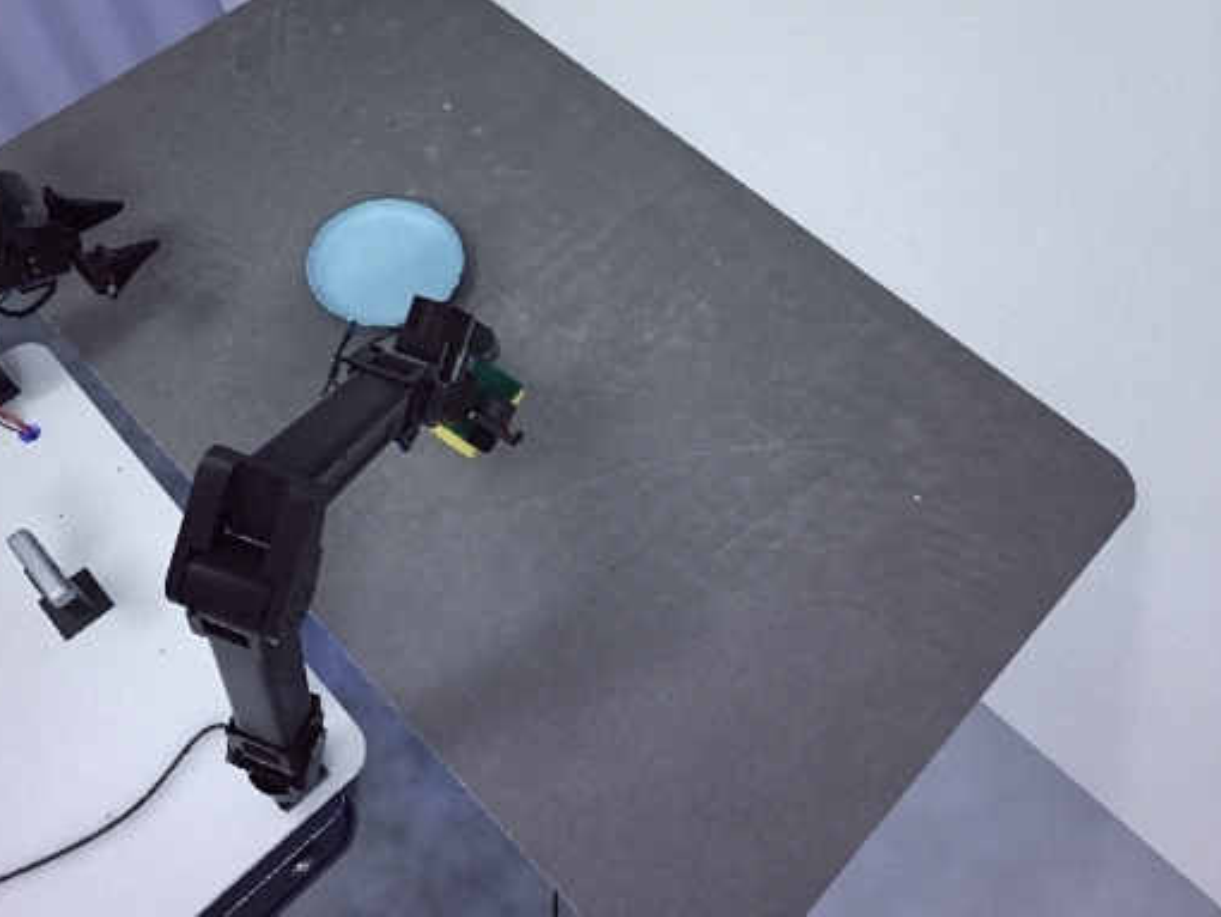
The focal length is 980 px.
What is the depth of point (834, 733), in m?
1.004
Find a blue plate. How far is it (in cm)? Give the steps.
Pixel: (403, 264)
Opposite edges: (318, 300), (449, 223)
Size in the image = sqrt((449 - 318)^2 + (300 - 223)^2) = 152 px
True size ≈ 19.8 cm
Distance = focal length * true size / size in the image = 980 * 19.8 / 152 = 127.7 cm
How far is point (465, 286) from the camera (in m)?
1.252
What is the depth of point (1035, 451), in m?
1.154
